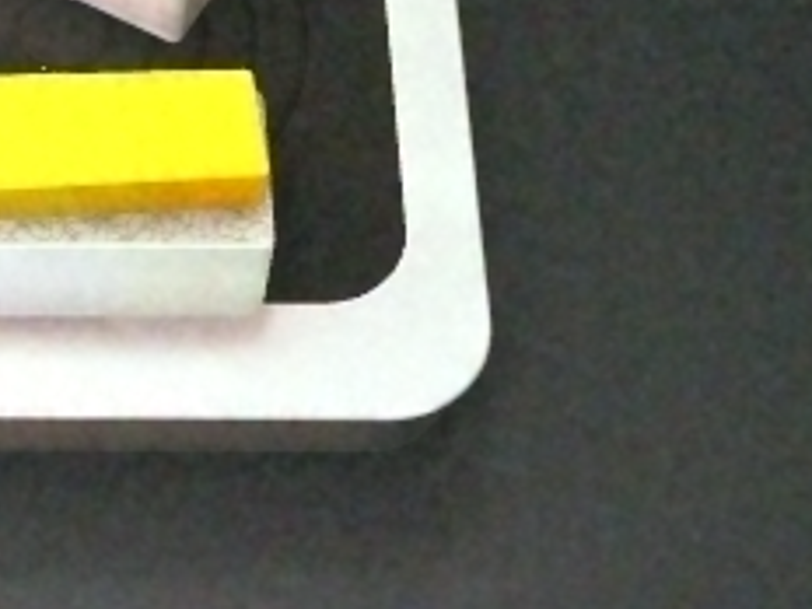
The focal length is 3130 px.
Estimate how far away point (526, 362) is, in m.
0.547
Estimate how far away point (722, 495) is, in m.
0.531
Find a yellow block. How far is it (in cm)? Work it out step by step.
Position in the image: (75, 159)
Edge pixels: (20, 73), (25, 216)
Size in pixels = sqrt((25 - 20)^2 + (216 - 73)^2) = 143 px
True size ≈ 2.4 cm
Depth = focal length * true size / size in pixels = 3130 * 2.4 / 143 = 52.5 cm
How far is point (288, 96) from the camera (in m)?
0.540
